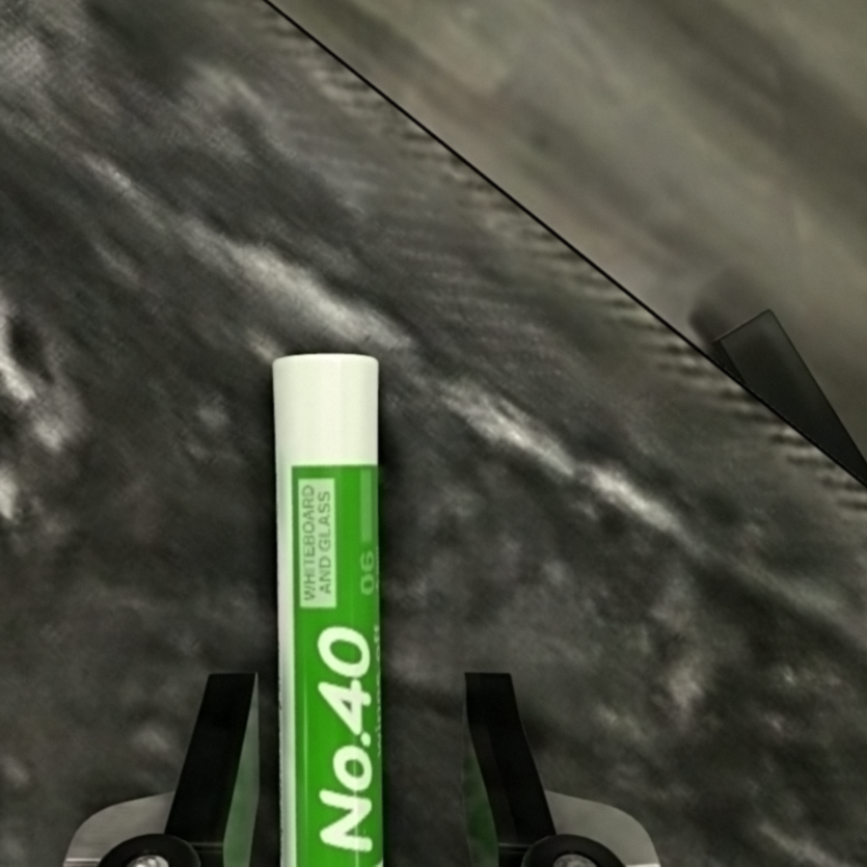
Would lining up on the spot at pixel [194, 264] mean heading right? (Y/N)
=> N
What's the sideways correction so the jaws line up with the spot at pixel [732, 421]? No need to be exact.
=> 3in right
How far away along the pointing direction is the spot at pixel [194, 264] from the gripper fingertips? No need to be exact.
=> approximately 2in
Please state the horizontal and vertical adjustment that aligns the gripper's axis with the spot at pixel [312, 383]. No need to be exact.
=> 0in left / 2in up
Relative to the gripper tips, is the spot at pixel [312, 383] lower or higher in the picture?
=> higher
